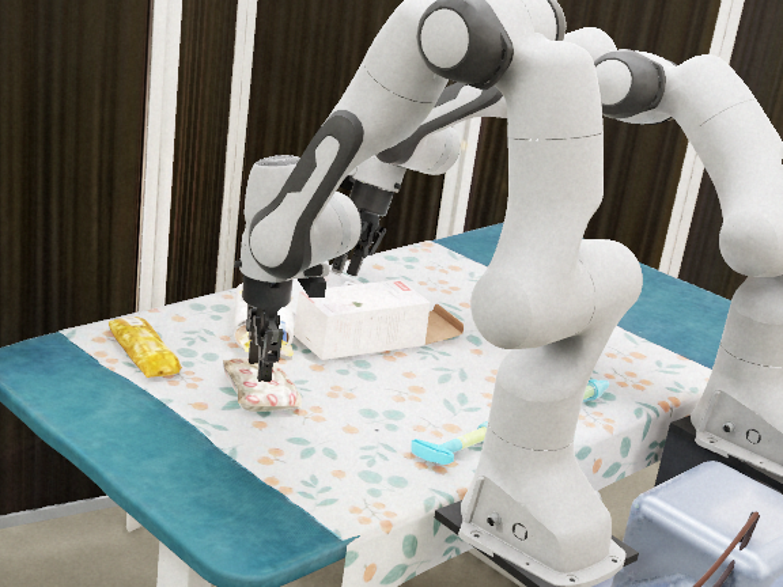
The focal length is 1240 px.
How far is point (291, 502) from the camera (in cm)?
166.2
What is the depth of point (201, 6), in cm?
254.4
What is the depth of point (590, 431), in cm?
190.6
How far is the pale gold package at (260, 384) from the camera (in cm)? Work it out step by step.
Physical size ≈ 9.8 cm
Edge pixels: (231, 384), (294, 384)
Size in pixels = 294 - 231 = 63 px
Depth = focal length * physical size / size in pixels = 1240 * 9.8 / 63 = 192.9 cm
